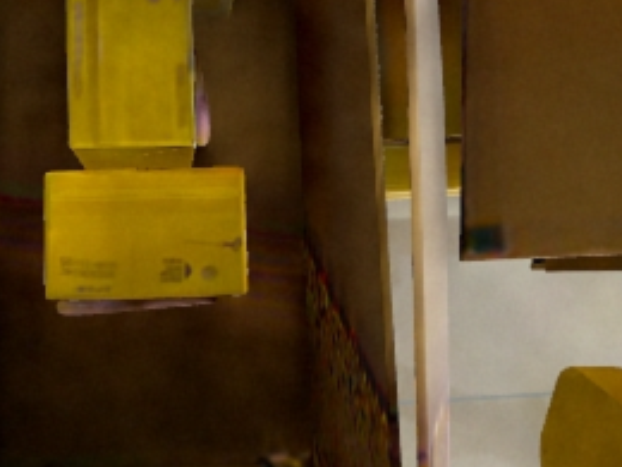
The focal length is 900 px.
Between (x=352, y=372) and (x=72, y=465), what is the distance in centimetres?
14.3

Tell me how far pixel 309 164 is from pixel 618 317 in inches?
21.17

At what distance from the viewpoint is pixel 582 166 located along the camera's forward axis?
0.895 feet

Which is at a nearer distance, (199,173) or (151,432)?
(199,173)

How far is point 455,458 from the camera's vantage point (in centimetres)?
79.8

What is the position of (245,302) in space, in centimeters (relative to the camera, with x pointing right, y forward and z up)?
(-2.9, 38.9, -3.0)

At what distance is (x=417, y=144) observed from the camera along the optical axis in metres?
0.244

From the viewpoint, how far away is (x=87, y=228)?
10.93 inches

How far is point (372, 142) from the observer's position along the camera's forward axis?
0.856ft

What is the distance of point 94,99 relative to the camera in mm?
280

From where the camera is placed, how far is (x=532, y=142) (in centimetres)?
27.3

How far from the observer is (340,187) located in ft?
1.015

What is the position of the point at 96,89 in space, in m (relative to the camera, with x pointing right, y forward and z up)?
(-0.068, 0.280, 0.046)

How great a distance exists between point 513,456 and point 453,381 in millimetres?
80

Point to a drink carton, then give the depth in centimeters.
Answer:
(123, 32), 28.3 centimeters

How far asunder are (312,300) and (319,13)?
0.118 metres
